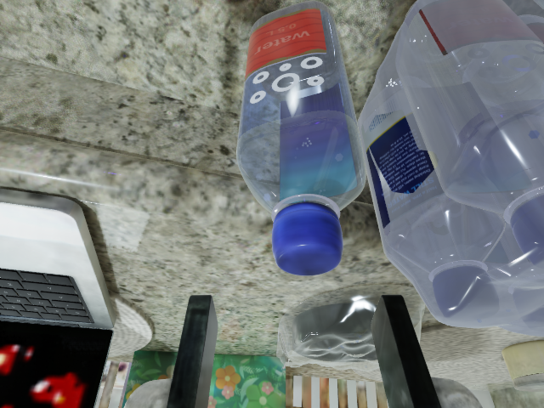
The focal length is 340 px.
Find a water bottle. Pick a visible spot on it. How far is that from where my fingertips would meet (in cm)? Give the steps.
Where the fingertips would meet: at (294, 298), depth ~ 12.1 cm
Water bottle: at (321, 133), depth ~ 14.5 cm
Forward = object depth - fingertip depth = 14.5 - 12.1 = 2.4 cm
Right of the fingertips ~ 1.3 cm
Down from the fingertips ~ -6.5 cm
Distance = sqrt(forward**2 + right**2 + down**2) = sqrt(2.4**2 + 1.3**2 + (-6.5)**2) = 7.0 cm
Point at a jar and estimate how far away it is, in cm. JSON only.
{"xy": [525, 365], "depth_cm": 39.8}
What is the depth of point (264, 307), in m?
0.353
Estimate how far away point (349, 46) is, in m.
0.250
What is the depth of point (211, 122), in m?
0.283
